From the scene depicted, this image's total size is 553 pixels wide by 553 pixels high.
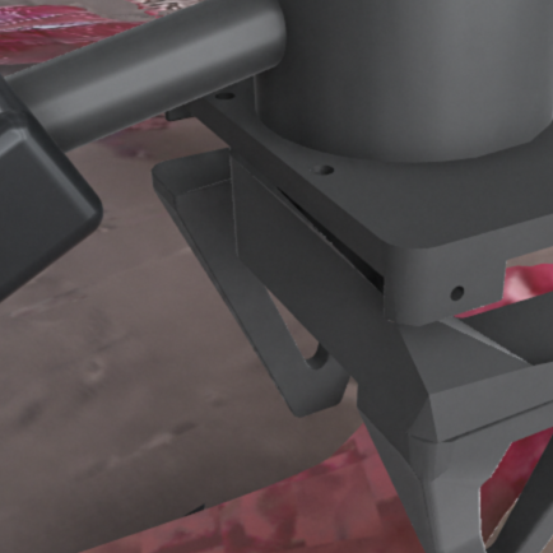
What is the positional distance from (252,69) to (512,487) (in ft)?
0.388

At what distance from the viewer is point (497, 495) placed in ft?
0.719

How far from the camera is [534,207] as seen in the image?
0.144m

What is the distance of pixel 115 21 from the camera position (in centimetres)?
62.4

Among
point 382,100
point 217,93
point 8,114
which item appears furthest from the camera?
point 217,93

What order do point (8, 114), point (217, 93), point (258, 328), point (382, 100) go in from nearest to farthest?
point (8, 114)
point (382, 100)
point (217, 93)
point (258, 328)

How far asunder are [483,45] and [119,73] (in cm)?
5.7

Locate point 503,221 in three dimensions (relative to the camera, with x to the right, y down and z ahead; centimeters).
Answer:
(3.4, -0.8, 14.0)

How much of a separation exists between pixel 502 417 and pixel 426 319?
0.065 ft

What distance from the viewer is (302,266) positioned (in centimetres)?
16.8

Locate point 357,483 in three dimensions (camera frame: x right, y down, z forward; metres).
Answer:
(0.020, 0.050, 0.228)

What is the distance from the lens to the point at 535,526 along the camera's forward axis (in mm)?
189

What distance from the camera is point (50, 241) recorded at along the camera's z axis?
0.141 meters

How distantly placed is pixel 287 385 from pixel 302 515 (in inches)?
1.69

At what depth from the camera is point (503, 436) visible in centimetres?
14.4

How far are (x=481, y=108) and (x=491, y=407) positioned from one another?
0.050 meters

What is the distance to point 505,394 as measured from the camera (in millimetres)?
141

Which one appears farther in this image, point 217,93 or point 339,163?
point 217,93

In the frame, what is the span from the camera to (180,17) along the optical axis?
0.156 meters

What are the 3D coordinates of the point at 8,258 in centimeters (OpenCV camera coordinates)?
(-3.8, -0.3, 14.0)

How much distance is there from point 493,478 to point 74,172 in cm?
13.0

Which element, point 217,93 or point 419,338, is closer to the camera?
point 419,338

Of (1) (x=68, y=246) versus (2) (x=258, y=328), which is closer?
(1) (x=68, y=246)
